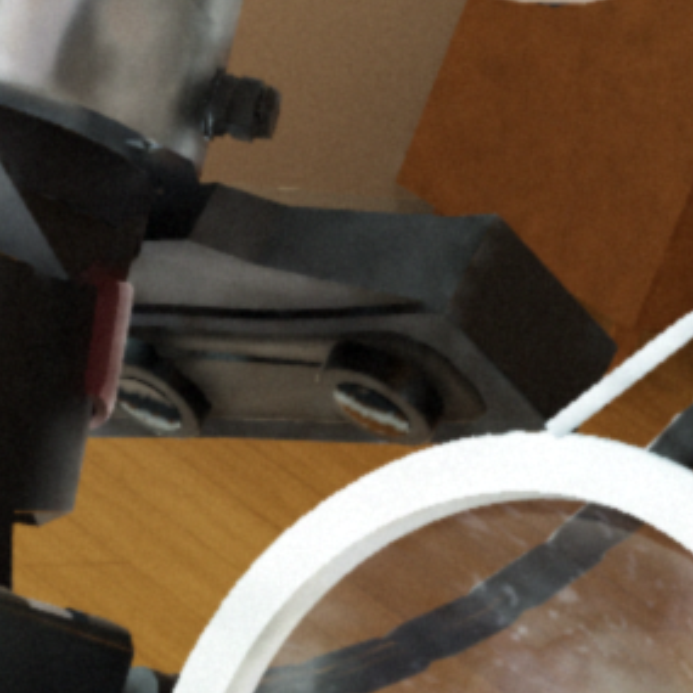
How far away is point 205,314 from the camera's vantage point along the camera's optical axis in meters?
0.669

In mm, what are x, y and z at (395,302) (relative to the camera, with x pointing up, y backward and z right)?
(7, -627, 8)

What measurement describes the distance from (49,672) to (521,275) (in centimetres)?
11.2

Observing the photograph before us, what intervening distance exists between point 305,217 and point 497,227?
3.1cm

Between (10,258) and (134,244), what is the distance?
0.100 ft

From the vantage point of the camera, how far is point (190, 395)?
0.687 m

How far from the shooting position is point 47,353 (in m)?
0.602

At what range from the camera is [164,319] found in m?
0.681

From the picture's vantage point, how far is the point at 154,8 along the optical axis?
603 millimetres

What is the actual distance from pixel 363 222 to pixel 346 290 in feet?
0.037

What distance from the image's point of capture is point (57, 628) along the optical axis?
22.03 inches

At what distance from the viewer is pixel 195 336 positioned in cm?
67.6

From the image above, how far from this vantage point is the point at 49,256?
60.0 cm

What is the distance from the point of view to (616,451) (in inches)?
19.31

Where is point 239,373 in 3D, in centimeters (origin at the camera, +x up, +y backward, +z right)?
(-0.5, -67.4, -1.8)

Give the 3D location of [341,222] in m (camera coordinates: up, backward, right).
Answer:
(0.020, -0.631, -0.001)

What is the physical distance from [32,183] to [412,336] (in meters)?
0.069
